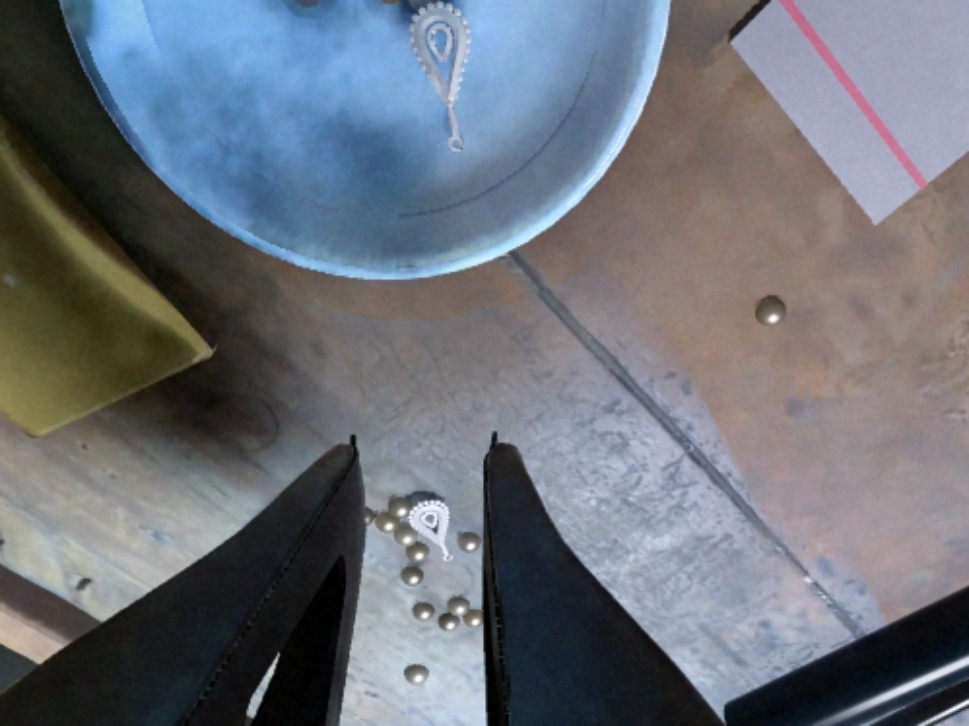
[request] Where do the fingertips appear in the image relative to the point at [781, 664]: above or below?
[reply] above
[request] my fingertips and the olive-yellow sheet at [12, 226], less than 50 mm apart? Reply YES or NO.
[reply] NO
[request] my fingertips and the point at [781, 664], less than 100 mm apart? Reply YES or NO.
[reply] NO
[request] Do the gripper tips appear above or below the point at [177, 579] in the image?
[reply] above
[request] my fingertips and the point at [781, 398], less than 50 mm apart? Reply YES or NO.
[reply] NO
